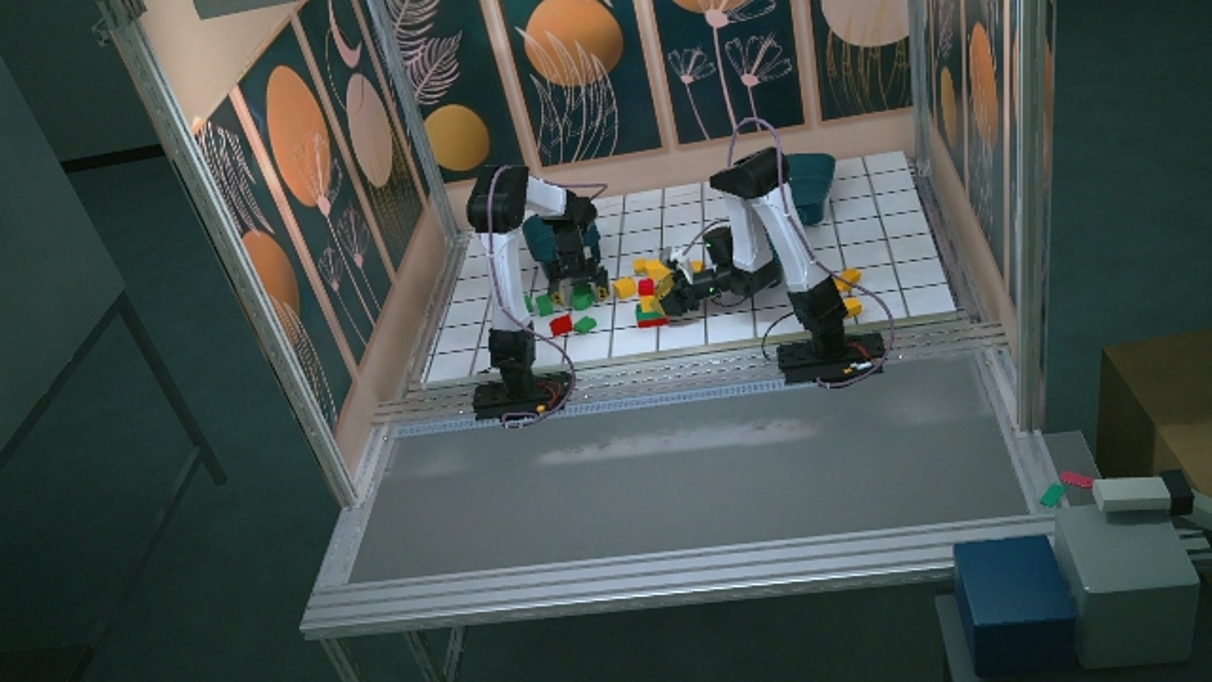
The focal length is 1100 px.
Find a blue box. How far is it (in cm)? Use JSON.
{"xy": [1036, 633], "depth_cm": 146.7}
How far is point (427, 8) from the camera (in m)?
2.57
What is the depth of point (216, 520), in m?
3.35
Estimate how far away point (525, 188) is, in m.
2.07
